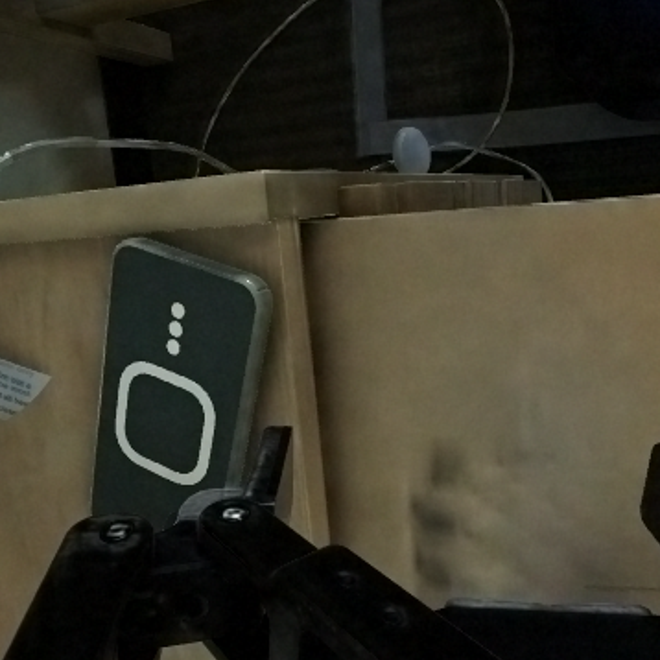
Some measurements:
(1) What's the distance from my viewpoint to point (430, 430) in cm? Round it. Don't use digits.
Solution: Twenty-seven centimetres.
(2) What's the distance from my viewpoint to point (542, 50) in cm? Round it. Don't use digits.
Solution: Eighty-five centimetres.
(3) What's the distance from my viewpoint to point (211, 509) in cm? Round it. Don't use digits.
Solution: Eleven centimetres.
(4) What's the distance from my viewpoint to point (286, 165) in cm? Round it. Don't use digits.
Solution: One hundred four centimetres.
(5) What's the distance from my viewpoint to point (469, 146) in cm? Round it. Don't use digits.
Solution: Eighty-eight centimetres.
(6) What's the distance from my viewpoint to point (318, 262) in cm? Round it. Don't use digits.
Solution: Twenty-eight centimetres.
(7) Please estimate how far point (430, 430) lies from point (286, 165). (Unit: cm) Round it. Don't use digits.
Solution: Eighty-three centimetres.
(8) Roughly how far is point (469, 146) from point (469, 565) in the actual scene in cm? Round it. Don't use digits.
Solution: Seventy-one centimetres.
